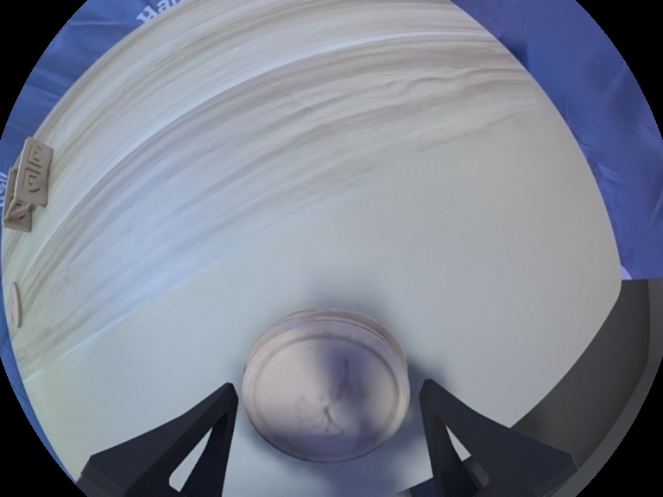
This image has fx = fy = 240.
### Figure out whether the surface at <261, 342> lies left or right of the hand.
Left

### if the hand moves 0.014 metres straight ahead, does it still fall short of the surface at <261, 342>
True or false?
True

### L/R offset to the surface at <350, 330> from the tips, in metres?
Right: 0.009 metres

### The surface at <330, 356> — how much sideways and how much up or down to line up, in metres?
Right: 0.001 metres / up: 0.020 metres

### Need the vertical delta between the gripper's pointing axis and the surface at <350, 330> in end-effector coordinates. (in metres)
Up: 0.032 metres

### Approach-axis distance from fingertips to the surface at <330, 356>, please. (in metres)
0.006 metres

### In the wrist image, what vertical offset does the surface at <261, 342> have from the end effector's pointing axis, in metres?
Up: 0.007 metres

